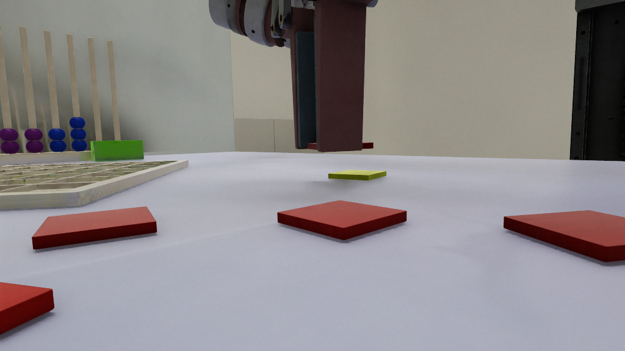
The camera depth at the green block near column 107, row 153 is 47 cm.
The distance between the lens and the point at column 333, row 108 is 16 cm.
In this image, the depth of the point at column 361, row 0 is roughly 15 cm.
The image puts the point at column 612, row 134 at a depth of 58 cm.
